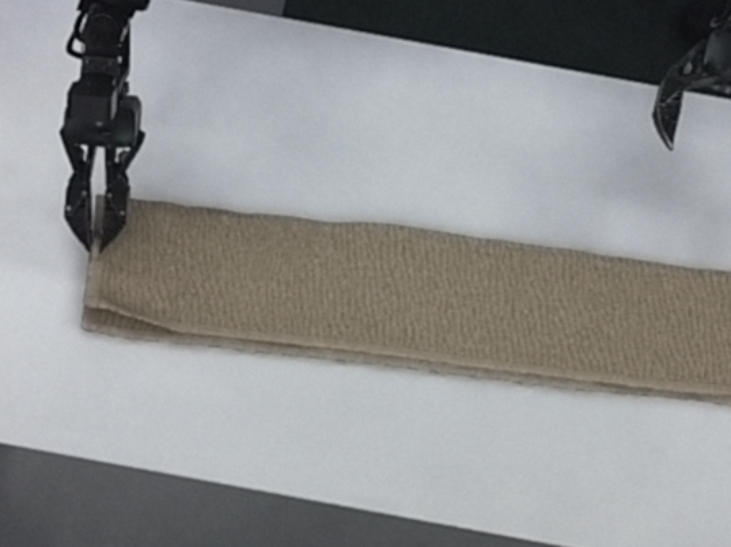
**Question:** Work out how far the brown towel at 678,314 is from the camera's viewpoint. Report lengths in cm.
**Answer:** 438 cm

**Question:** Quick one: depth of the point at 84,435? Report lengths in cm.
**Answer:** 427 cm

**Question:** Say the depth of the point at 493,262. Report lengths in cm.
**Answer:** 439 cm

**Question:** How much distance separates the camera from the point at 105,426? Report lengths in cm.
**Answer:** 428 cm

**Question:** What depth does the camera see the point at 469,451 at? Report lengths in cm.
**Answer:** 429 cm

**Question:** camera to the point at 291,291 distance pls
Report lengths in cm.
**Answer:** 436 cm

